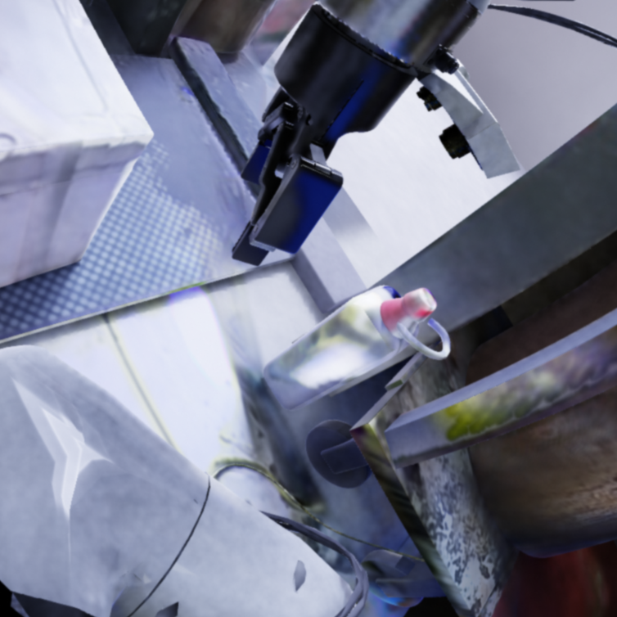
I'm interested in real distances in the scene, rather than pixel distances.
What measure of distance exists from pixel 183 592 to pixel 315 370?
0.470 meters

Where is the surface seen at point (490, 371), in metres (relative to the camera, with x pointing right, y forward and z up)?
(0.285, 0.617, -0.102)

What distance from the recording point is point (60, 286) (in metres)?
0.541

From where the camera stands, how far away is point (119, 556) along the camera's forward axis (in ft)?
0.423

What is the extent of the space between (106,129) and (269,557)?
412mm

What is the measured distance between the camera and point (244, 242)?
275 millimetres

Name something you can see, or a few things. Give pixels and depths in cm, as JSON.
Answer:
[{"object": "jug", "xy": [335, 355], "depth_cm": 57.3}]

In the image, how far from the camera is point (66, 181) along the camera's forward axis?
39.1cm

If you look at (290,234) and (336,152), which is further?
(336,152)

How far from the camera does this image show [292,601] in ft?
0.538

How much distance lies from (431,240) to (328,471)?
949 millimetres

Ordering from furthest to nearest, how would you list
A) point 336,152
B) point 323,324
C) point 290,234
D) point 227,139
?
point 336,152, point 227,139, point 323,324, point 290,234

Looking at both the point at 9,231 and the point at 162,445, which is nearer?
the point at 162,445

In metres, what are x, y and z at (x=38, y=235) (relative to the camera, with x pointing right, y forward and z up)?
(-0.333, 0.440, 0.084)

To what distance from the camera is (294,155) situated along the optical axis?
0.215 metres

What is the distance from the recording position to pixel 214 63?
101.1 cm

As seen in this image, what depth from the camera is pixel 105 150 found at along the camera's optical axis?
1.279ft

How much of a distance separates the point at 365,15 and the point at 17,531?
0.833ft
